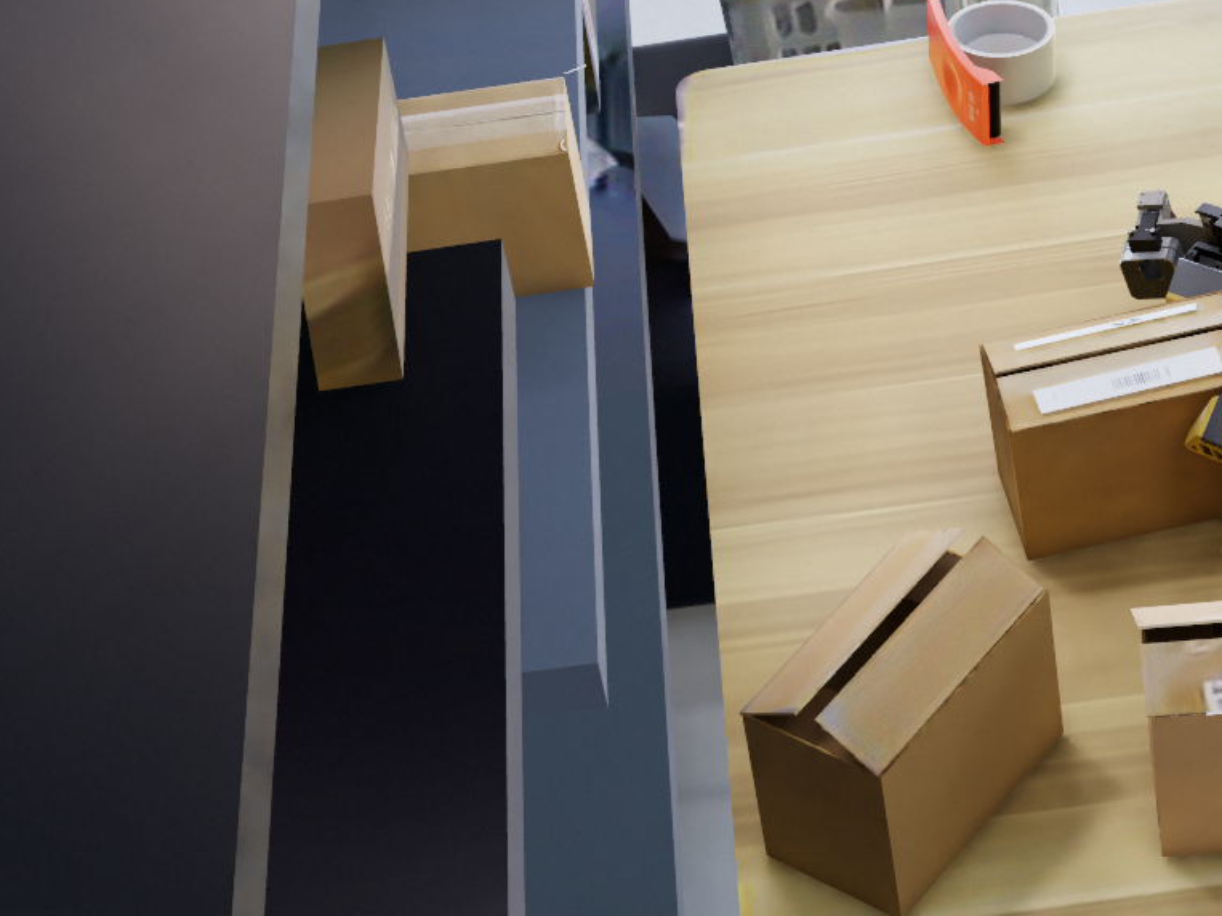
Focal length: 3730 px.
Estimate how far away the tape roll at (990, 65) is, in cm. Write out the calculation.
True span ≈ 10.1 cm
Opposite edges: (932, 65), (1055, 65)
Span in pixels = 1055 - 932 = 123 px
Distance = focal length * true span / span in pixels = 3730 * 10.1 / 123 = 306.3 cm
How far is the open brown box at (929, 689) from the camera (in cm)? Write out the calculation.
True span ≈ 24.4 cm
Opposite edges: (781, 862), (1028, 574)
Span in pixels = sqrt((1028 - 781)^2 + (862 - 574)^2) = 379 px
Distance = focal length * true span / span in pixels = 3730 * 24.4 / 379 = 240.1 cm
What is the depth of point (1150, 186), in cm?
290.2
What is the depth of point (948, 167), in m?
2.972
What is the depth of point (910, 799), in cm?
231.1
